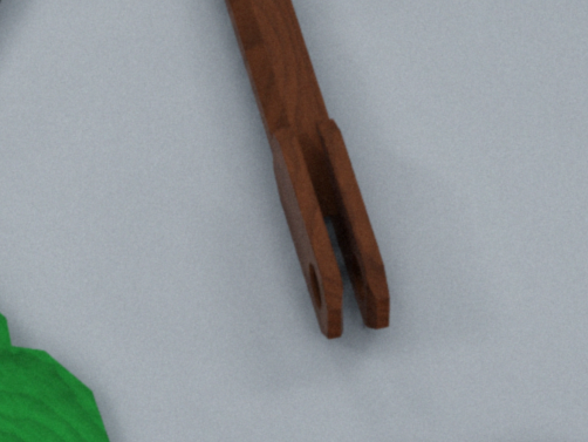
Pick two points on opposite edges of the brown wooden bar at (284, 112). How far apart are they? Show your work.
True size ~ 1.7 cm
Opposite edges: (261, 120), (324, 101)
Apparent size = sqrt((324 - 261)**2 + (120 - 101)**2) = 66 px
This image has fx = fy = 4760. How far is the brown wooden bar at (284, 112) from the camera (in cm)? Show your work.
Distance = focal length * true size / apparent size = 4760 * 1.7 / 66 = 122.6 cm
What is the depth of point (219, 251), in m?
1.232
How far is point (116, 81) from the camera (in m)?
1.263
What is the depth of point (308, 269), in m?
1.214
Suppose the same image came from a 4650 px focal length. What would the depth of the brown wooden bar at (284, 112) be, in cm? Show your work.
Distance = focal length * true size / apparent size = 4650 * 1.7 / 66 = 119.8 cm
